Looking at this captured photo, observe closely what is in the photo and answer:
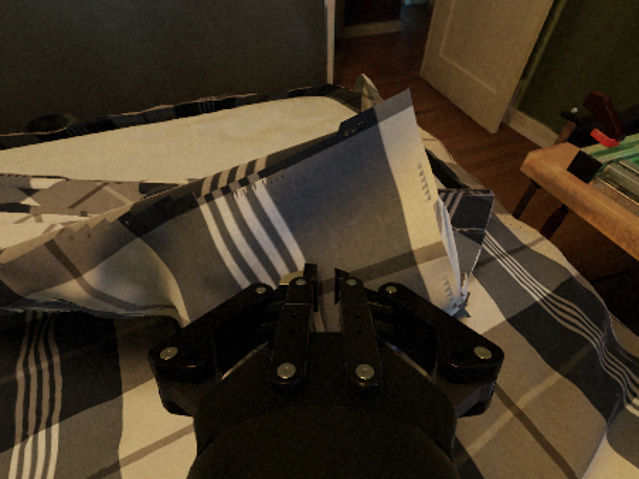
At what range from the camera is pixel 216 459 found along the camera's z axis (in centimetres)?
7.2

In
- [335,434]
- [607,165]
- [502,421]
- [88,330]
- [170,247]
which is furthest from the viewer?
[607,165]

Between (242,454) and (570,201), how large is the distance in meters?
0.596

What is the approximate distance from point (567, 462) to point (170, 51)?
203.1cm

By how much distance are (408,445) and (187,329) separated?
3.71 inches

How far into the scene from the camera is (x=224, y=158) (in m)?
0.673

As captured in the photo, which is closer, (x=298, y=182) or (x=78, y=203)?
(x=298, y=182)

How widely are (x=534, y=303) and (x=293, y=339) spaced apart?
1.454ft

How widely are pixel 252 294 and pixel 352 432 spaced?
9.3 cm

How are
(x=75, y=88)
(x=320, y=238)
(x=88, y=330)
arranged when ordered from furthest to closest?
(x=75, y=88)
(x=88, y=330)
(x=320, y=238)

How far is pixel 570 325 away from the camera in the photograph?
416 mm

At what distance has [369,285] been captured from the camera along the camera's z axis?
0.542 feet

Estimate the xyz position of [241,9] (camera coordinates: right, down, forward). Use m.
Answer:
(-0.396, -1.171, 1.646)

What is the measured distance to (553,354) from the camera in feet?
1.287

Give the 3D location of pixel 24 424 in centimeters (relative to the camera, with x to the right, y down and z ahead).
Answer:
(-31.5, 19.7, 36.3)

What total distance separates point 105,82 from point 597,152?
1.986 metres

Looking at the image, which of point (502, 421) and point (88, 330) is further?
point (88, 330)

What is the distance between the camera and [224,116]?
0.808m

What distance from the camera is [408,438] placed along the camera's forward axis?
0.073 meters

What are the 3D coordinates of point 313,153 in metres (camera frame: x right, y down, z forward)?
(-0.003, -0.039, 0.149)

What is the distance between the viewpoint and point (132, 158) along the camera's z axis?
684 mm

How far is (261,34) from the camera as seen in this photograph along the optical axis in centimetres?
176.4
